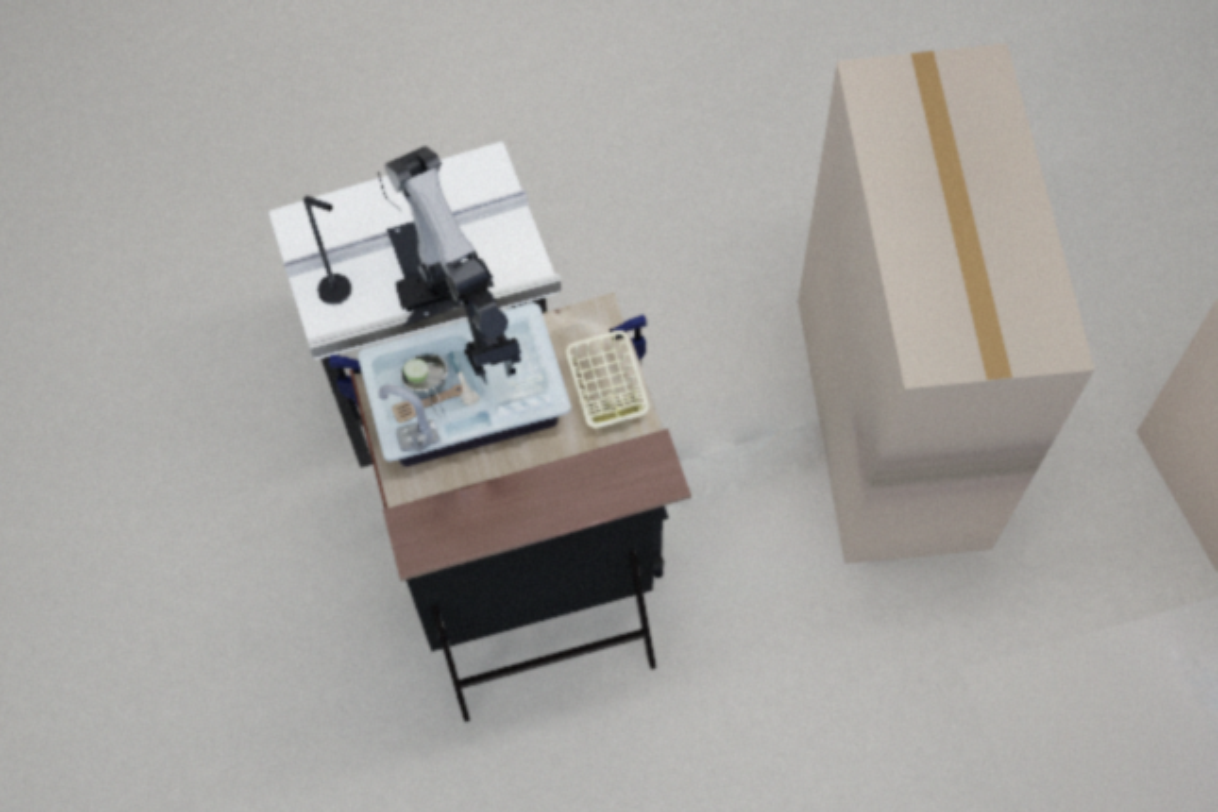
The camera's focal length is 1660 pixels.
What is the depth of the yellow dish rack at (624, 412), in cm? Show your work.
Physical span ≈ 18.6 cm
Opposite edges: (594, 336), (619, 420)
Apparent span = sqrt((619 - 594)^2 + (420 - 336)^2) = 88 px
Depth = focal length * physical span / apparent span = 1660 * 18.6 / 88 = 350.9 cm
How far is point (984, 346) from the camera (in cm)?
317.6
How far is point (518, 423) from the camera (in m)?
3.364
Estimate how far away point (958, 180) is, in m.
3.349
